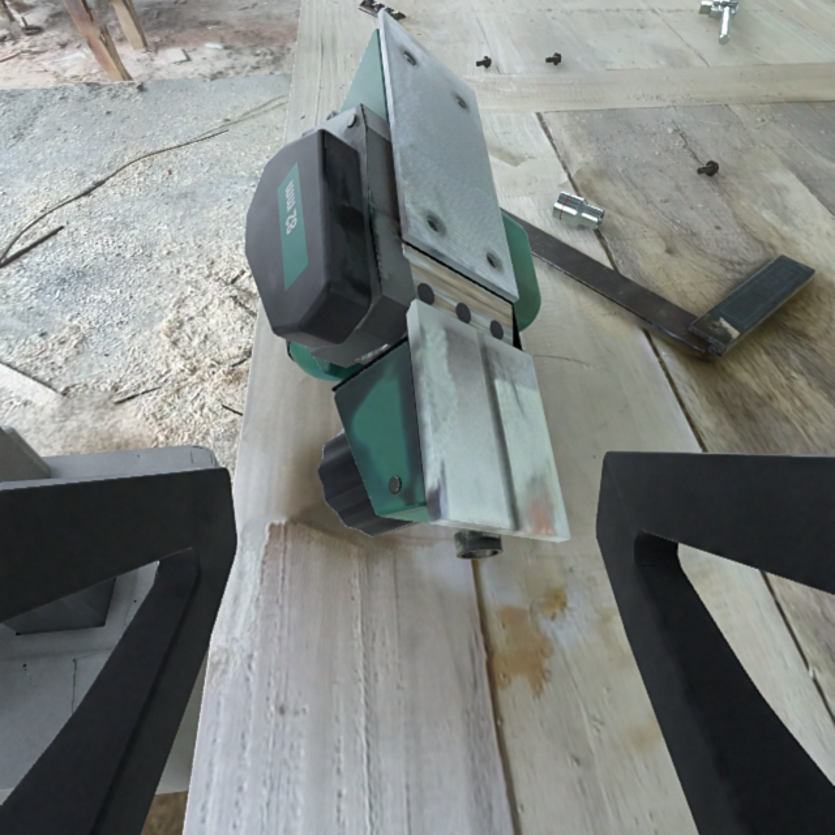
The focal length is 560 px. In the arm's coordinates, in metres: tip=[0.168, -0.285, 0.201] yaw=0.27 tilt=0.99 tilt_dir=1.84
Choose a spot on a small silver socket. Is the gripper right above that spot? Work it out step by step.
Small silver socket: at (568, 202)
Going straight down, the gripper lands at: (417, 727)
Error right in the image: about 0.124 m
Error up in the image: about 0.377 m
Image right, in the arm's axes = (cos(yaw), sin(yaw)) = (cos(0.27), sin(0.27)) = (0.964, 0.267)
Image up, in the arm's axes = (-sin(yaw), cos(yaw)) = (-0.267, 0.964)
Move = error right * image right + error up * image up = 0.124 * (0.964, 0.267) + 0.377 * (-0.267, 0.964) = (0.019, 0.397) m
New position = tip + move = (0.168, -0.285) + (0.019, 0.397) = (0.187, 0.112) m
Distance to move = sqrt(0.019^2 + 0.397^2) = 0.397 m
Lined up (within 0.02 m)? 0.397 >= 0.02, so no
